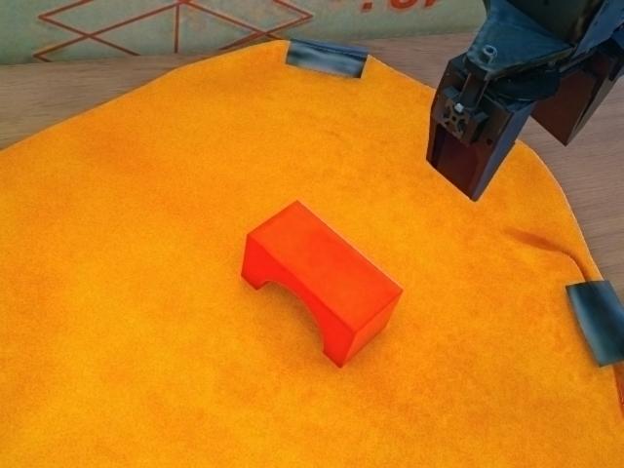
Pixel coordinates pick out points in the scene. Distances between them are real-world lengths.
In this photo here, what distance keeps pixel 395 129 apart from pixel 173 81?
0.118m

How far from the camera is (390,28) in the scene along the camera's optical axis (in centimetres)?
41.4

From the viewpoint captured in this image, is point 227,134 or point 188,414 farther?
point 227,134

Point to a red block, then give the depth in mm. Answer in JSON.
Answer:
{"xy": [312, 272], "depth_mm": 258}

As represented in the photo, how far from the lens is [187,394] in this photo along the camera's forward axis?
0.251 metres

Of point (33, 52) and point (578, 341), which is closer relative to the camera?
point (578, 341)

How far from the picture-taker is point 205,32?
374 mm

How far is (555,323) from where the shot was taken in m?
0.297

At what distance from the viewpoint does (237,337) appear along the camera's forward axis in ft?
0.883

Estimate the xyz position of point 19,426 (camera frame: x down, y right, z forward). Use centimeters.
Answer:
(6.6, -10.0, 23.4)

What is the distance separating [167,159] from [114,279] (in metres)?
0.071

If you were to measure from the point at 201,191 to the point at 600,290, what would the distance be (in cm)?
18.5

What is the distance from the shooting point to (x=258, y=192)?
317mm

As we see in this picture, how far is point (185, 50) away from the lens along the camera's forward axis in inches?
14.87

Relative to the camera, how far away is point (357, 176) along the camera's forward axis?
1.095ft

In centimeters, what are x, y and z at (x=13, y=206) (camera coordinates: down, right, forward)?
(-1.2, -12.7, 29.0)

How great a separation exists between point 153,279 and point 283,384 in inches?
2.72

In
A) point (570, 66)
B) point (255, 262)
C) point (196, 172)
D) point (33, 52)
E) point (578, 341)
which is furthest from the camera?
point (33, 52)
